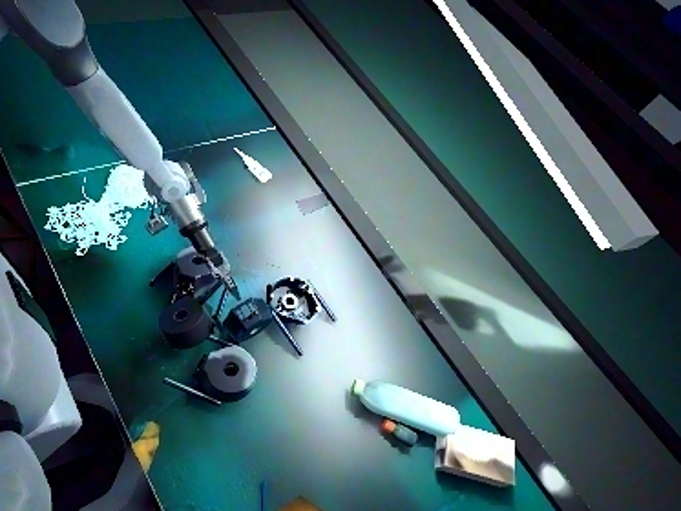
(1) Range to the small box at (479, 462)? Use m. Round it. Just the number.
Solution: 0.96
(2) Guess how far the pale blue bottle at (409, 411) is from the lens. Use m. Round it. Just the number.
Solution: 0.97
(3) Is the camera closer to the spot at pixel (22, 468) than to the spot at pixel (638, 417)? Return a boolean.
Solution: true
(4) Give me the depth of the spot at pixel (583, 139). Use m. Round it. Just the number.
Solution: 0.67
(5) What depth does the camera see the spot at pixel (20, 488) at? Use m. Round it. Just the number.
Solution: 0.37
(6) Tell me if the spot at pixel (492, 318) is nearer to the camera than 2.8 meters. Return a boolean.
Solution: true
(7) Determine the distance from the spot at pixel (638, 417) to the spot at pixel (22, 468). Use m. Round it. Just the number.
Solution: 1.55
